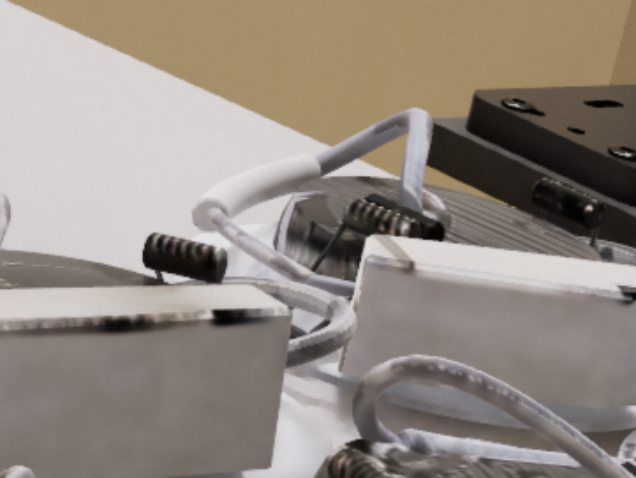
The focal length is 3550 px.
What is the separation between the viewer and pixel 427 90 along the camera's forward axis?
146.2cm

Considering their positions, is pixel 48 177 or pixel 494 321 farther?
pixel 48 177

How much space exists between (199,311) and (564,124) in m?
0.342

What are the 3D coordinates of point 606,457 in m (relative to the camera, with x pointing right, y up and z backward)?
(0.053, -0.040, -0.651)

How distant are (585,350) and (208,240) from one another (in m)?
0.115

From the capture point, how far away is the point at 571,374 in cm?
76.5

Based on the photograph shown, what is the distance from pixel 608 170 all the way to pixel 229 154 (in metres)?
0.100

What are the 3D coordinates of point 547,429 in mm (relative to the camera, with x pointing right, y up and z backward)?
(42, -35, -649)

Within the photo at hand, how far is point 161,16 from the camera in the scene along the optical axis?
1553 mm

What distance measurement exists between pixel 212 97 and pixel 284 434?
31.2 centimetres

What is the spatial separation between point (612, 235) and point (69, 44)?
6.89 inches

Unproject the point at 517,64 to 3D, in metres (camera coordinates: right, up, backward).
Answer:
(0.080, 0.070, -1.432)

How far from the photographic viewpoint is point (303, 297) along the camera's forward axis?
0.702 m

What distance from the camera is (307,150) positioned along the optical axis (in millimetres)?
955

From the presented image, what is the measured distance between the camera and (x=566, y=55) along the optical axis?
1.416m

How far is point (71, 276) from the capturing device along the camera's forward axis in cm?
70.0

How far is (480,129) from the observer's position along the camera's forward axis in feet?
3.166

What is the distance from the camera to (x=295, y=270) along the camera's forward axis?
76.0 cm

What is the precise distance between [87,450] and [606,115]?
0.382 metres
